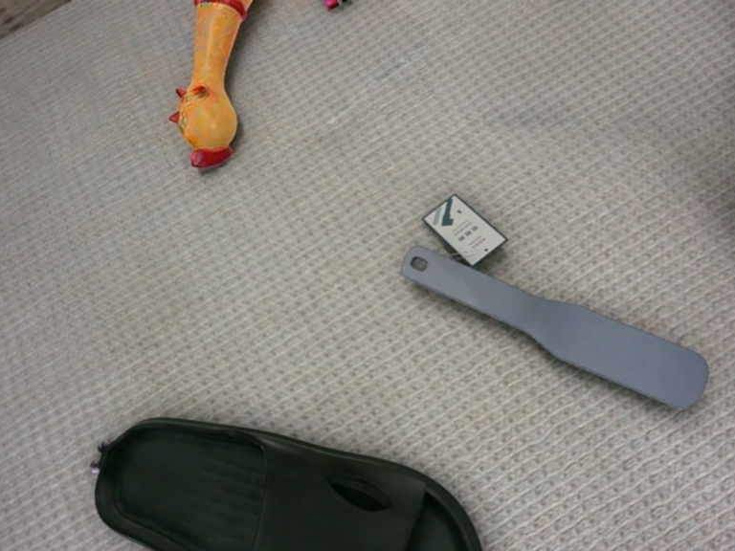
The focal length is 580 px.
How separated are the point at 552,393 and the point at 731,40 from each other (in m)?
0.324

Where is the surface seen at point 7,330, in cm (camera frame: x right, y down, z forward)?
(-30.2, 4.6, 51.4)

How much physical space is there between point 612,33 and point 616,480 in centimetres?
35.8

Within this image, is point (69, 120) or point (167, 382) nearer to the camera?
point (167, 382)

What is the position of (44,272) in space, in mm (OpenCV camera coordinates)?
(-278, -3, 525)

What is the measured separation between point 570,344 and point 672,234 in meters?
0.122

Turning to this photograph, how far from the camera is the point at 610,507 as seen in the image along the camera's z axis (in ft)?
1.201

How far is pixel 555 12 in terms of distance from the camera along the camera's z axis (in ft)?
1.612

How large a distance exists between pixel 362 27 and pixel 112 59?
0.813 feet

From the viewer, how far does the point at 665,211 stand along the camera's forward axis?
418 mm

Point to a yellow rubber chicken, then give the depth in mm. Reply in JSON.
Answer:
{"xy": [211, 138], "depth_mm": 495}

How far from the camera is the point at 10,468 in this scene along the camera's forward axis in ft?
1.550

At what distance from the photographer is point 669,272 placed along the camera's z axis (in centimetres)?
40.4

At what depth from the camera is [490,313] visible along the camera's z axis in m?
0.392

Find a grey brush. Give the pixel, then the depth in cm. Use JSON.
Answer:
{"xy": [582, 327], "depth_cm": 37.9}

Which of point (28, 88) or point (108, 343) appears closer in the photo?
point (108, 343)

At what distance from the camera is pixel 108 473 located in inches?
16.96

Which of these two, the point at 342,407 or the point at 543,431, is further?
the point at 342,407

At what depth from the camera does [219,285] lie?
48.2 cm
